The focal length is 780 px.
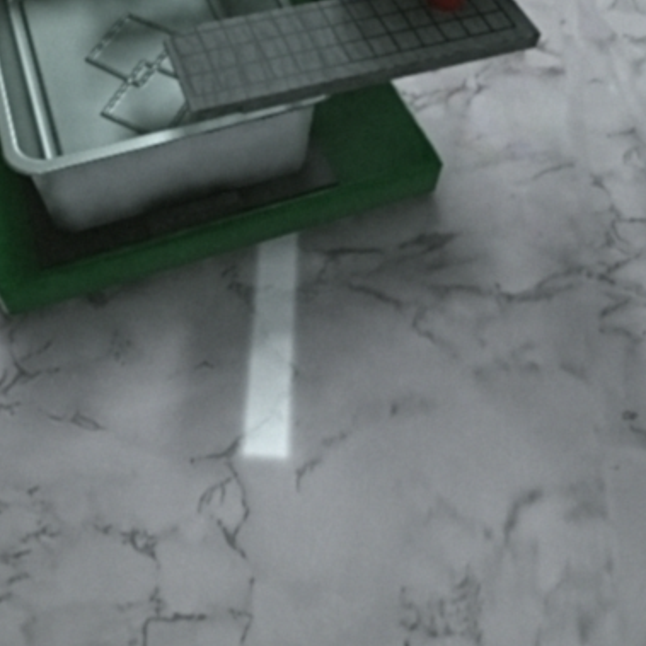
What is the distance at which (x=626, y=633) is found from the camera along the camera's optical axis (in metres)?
0.369

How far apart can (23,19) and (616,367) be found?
413 millimetres

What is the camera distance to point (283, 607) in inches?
14.23

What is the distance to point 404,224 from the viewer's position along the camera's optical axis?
1.509 ft

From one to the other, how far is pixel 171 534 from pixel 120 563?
2.5cm

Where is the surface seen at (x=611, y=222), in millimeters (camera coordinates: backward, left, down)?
(-471, -173, -62)

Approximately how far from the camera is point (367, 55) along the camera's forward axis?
0.335 metres

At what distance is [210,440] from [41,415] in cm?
8.5

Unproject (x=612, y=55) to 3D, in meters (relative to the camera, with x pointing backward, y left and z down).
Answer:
(-0.540, -0.207, -0.191)

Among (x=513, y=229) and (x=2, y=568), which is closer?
(x=2, y=568)

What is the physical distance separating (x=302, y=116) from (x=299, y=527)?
7.74 inches

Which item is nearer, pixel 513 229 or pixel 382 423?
pixel 382 423

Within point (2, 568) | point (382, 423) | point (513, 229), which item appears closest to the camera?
point (2, 568)

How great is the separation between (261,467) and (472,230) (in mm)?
186

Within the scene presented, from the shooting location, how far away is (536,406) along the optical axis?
1.357 ft

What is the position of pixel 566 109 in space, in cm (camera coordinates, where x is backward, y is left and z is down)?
(-51.2, -16.3, -14.3)

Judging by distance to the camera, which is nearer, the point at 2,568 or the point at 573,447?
the point at 2,568

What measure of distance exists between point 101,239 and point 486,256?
0.217 metres

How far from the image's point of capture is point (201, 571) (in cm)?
36.5

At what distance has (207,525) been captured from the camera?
0.374 m

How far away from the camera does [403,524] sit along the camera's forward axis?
382 millimetres

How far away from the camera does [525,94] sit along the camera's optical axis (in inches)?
20.33

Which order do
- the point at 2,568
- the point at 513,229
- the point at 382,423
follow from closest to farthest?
the point at 2,568 < the point at 382,423 < the point at 513,229
